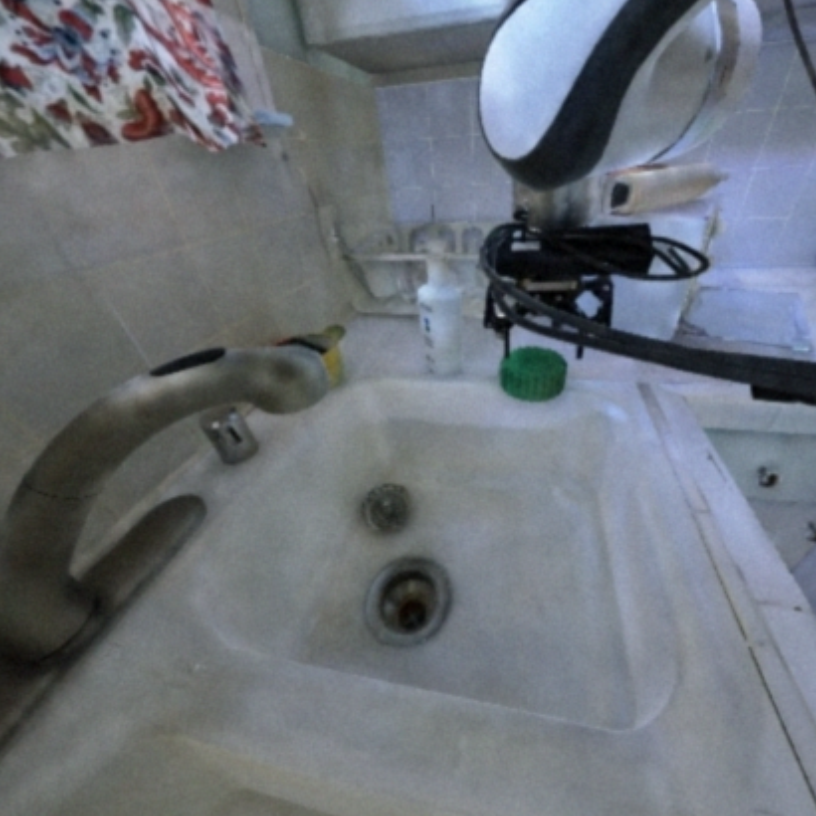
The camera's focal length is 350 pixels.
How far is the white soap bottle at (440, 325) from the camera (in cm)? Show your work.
Physical size ≈ 14.3 cm
Edges: (439, 284), (442, 375)
Size in pixels = √((442 − 439)² + (375 − 284)²) = 91 px
Distance from the camera = focal length × physical size / size in pixels = 350 × 14.3 / 91 = 55.0 cm
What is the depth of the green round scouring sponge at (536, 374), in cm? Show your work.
Physical size ≈ 9.1 cm
Edges: (499, 374), (565, 374)
Size in pixels = 565 − 499 = 66 px
Distance from the camera = focal length × physical size / size in pixels = 350 × 9.1 / 66 = 48.3 cm
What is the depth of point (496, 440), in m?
0.58
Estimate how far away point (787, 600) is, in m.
0.27
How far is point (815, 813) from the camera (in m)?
0.18
